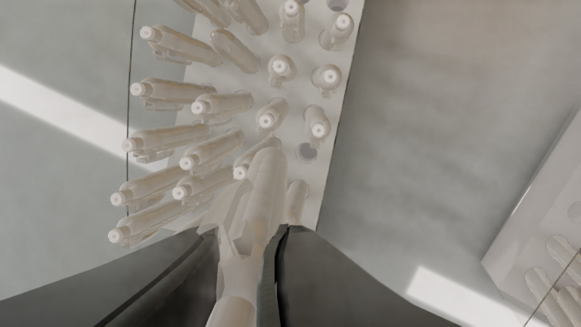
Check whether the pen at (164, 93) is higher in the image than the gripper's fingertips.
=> Yes.
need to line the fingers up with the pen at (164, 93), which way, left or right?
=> Left for the pen at (164, 93).
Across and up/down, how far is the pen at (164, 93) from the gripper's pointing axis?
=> Go 1.5 inches to the left and 1.1 inches down.
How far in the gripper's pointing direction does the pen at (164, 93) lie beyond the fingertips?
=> Approx. 6.3 inches.
